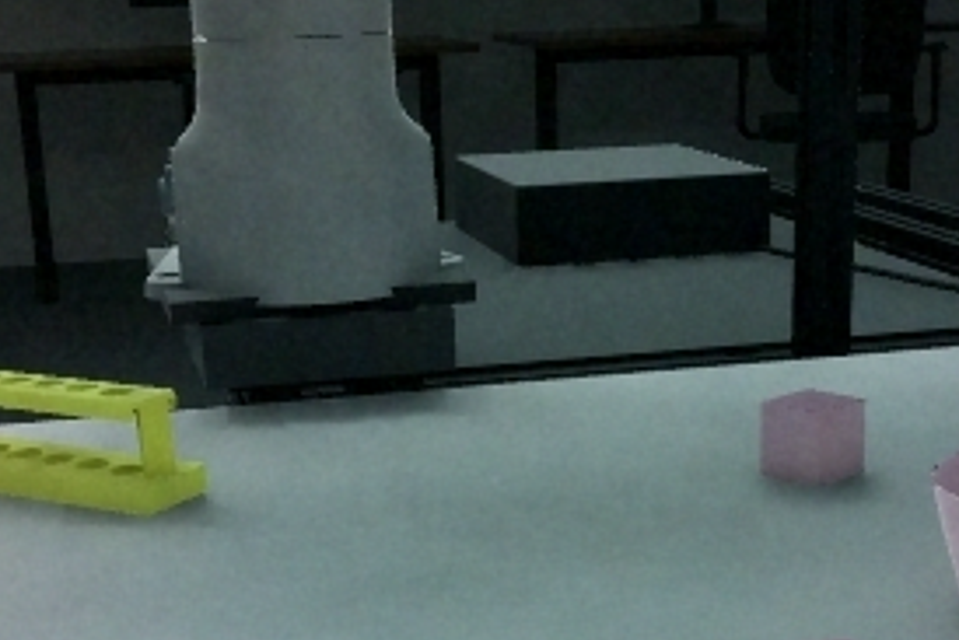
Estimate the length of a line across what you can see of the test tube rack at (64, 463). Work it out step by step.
Actual size ≈ 5.7 cm
Edges: (13, 496), (27, 374)
Size in the image = √((27 − 13)² + (496 − 374)²) = 123 px
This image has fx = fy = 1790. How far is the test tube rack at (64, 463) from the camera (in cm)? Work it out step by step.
Depth = focal length × actual size ÷ size in the image = 1790 × 5.7 ÷ 123 = 83.0 cm
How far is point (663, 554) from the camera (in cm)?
73.2
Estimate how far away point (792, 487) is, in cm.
81.6
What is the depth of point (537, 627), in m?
0.657
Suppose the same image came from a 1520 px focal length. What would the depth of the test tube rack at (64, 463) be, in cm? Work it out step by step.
Depth = focal length × actual size ÷ size in the image = 1520 × 5.7 ÷ 123 = 70.4 cm
